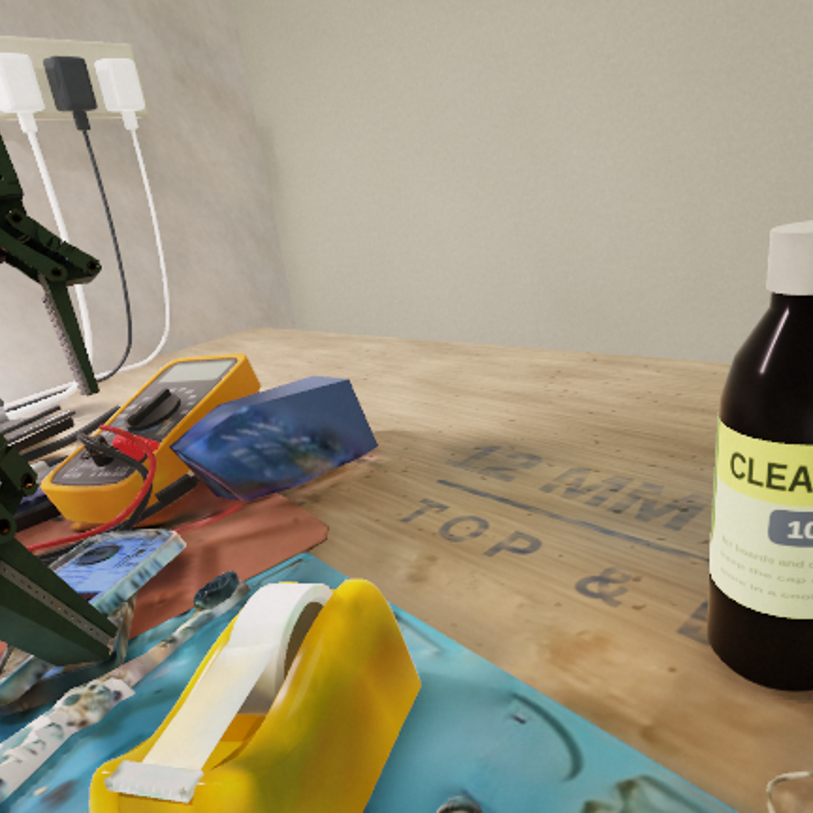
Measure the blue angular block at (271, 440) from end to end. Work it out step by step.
True size ≈ 12.6 cm
Opposite edges: (188, 468), (362, 410)
Size in pixels = √((362 - 188)² + (468 - 410)²) = 183 px
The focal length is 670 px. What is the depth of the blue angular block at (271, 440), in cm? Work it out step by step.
Distance = focal length × true size / size in pixels = 670 × 12.6 / 183 = 46.1 cm
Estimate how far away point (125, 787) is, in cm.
16.4
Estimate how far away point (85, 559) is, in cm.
35.8
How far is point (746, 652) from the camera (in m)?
0.231
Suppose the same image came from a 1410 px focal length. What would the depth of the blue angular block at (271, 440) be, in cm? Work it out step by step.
Distance = focal length × true size / size in pixels = 1410 × 12.6 / 183 = 97.1 cm
